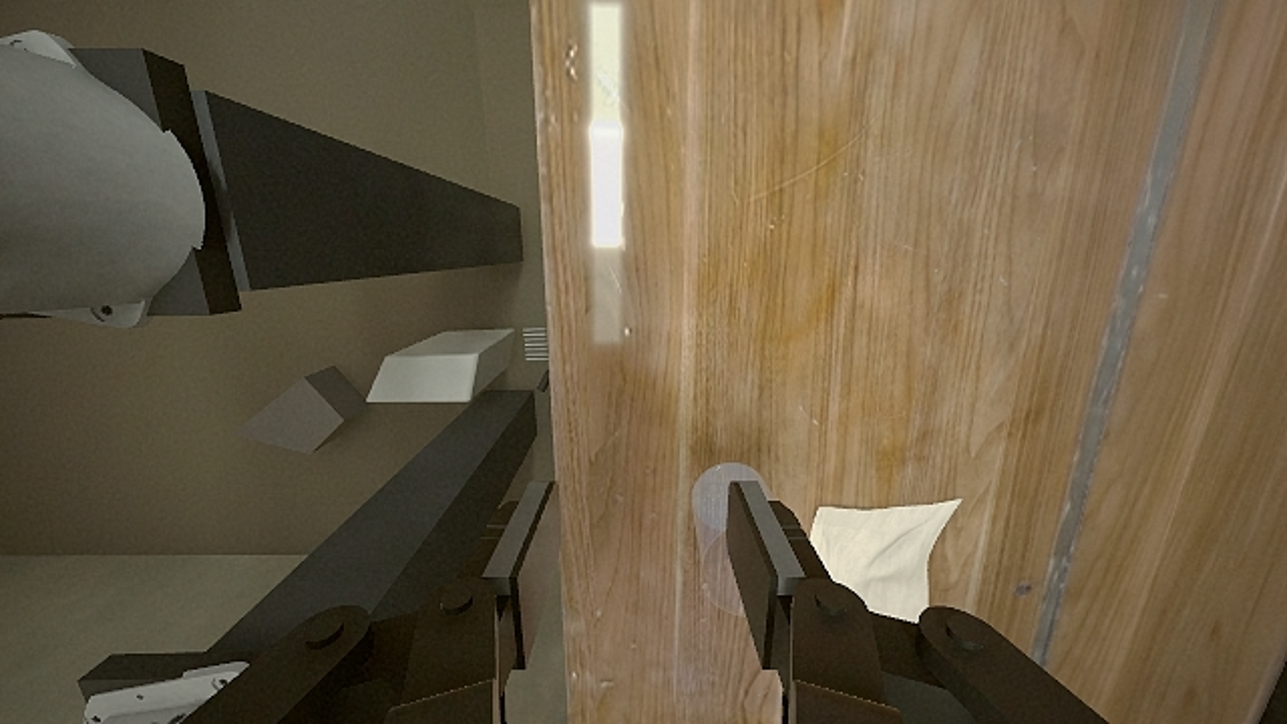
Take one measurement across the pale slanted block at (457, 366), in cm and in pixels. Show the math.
Real size: about 30.5 cm
Endpoints: (380, 366), (506, 366)
Size in pixels = 506 - 380 = 126 px
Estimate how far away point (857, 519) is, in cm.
39.5
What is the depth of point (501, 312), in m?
1.219
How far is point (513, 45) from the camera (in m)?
1.061
